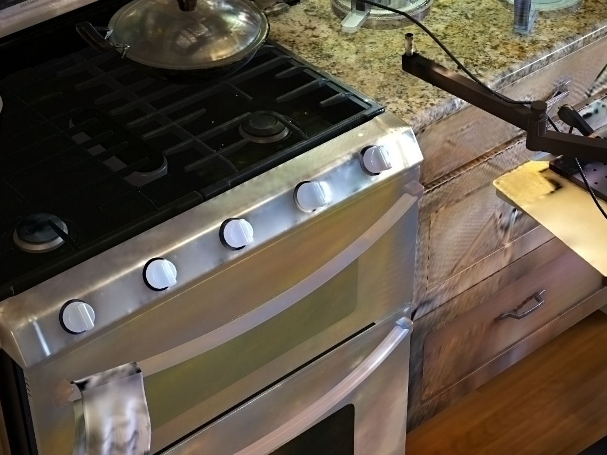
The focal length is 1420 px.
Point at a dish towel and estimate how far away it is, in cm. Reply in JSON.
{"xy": [105, 404], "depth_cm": 202.4}
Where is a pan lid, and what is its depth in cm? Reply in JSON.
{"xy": [202, 38], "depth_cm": 234.9}
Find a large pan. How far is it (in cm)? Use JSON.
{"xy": [97, 40], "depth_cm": 231.2}
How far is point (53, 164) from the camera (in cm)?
224.1
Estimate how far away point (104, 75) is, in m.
2.428
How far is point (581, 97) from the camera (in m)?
2.713
